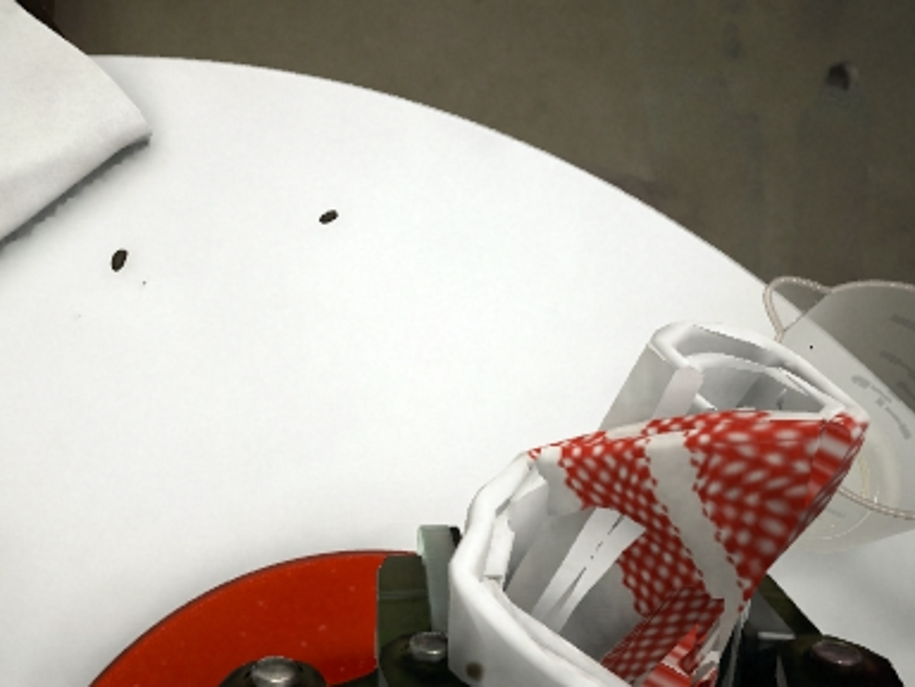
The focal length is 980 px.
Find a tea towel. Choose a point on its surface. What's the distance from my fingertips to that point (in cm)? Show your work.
Where the fingertips would meet: at (551, 579), depth ≈ 16.3 cm
Tea towel: at (649, 547), depth ≈ 11.3 cm
Ahead = object depth - fingertip depth = 11.3 - 16.3 = -5.0 cm
Right of the fingertips ≈ 0.0 cm
Down from the fingertips ≈ -1.6 cm
Total distance = √(ahead² + right² + down²) = √((-5.0)² + 0.0² + (-1.6)²) = 5.2 cm
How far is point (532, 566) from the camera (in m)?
0.116
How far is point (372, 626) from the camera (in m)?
0.352
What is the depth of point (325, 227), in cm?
45.7
